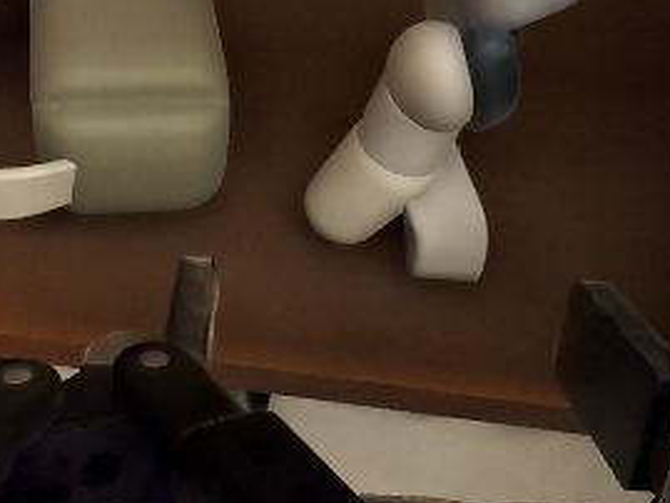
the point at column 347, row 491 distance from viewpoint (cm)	9
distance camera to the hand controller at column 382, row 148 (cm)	29
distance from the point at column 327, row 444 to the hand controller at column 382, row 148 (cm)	60
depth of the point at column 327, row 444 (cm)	85
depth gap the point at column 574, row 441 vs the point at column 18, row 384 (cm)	80
